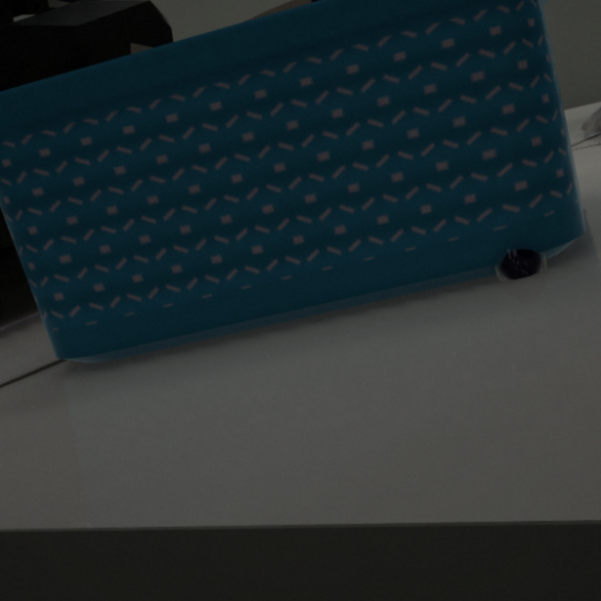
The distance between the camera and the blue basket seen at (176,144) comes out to 270 mm.
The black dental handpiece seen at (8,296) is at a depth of 423 mm.
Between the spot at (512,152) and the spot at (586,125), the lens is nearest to the spot at (512,152).
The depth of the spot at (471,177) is 258 mm.
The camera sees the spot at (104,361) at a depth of 293 mm.
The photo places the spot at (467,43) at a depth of 252 mm.
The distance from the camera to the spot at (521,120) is 257 mm.
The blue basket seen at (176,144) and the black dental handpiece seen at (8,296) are 173 mm apart.
